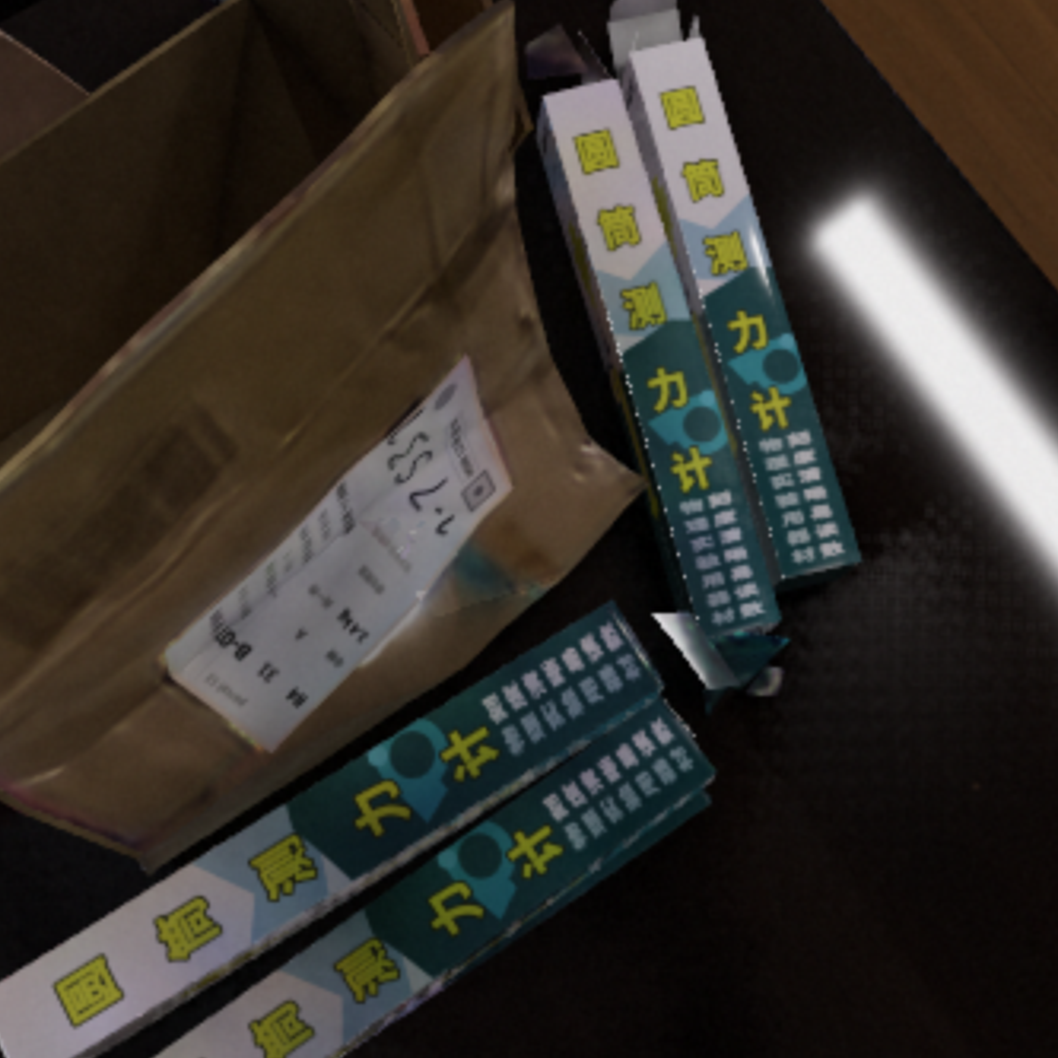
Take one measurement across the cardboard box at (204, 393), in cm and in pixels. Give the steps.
Actual size: about 23.3 cm
Edges: (28, 48), (374, 725)
Size in the image = sqrt((374 - 28)^2 + (725 - 48)^2) = 760 px
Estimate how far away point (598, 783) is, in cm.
44.2
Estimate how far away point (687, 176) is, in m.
0.523
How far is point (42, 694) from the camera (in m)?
0.352
